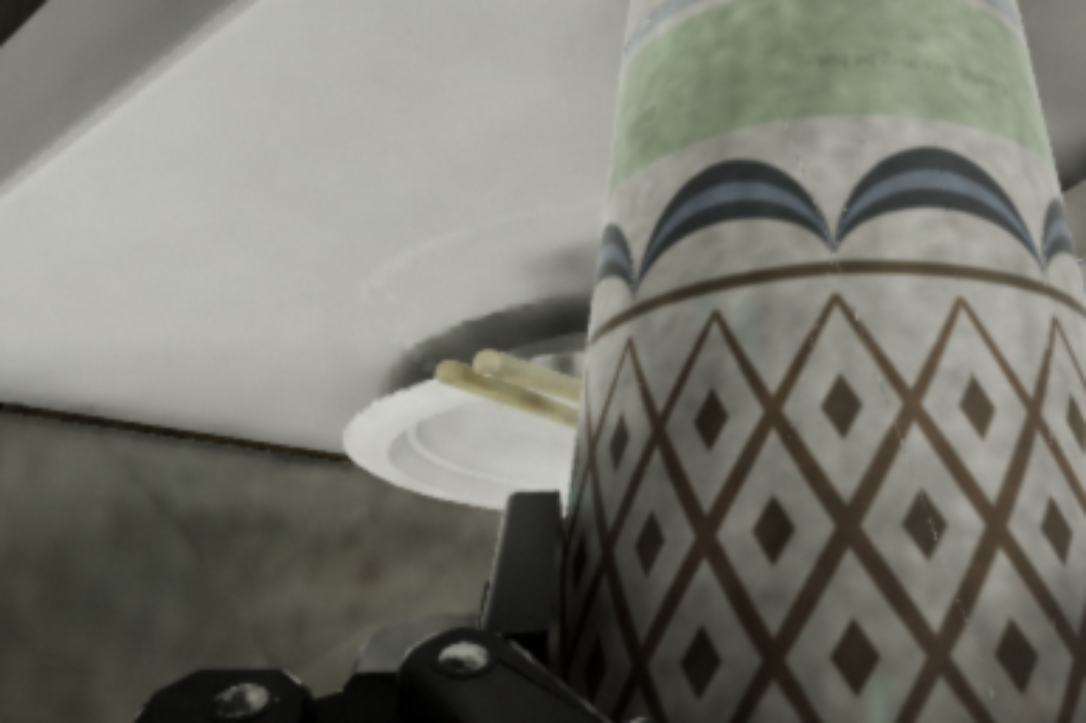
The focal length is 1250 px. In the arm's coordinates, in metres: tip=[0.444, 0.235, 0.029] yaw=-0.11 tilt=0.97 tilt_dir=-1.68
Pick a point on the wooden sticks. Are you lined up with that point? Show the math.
Wooden sticks: at (555, 381)
Spot straight below the gripper: (819, 373)
Offset right in the picture ~ -0.040 m
Offset up in the picture ~ -0.102 m
Picture right, in the arm's axes = (cos(yaw), sin(yaw)) = (cos(-0.11), sin(-0.11)) = (0.994, -0.110)
Picture up, in the arm's axes = (-sin(yaw), cos(yaw)) = (0.110, 0.994)
Move = offset right * picture right + offset up * picture up = -0.040 * (0.994, -0.110) + (-0.102) * (0.110, 0.994) = (-0.051, -0.097) m
New position = tip + move = (0.444, 0.235) + (-0.051, -0.097) = (0.393, 0.138) m
Length of the move = sqrt((-0.051)**2 + (-0.097)**2) = 0.110 m
Lined up (within 0.02 m)? 0.110 >= 0.02, so no
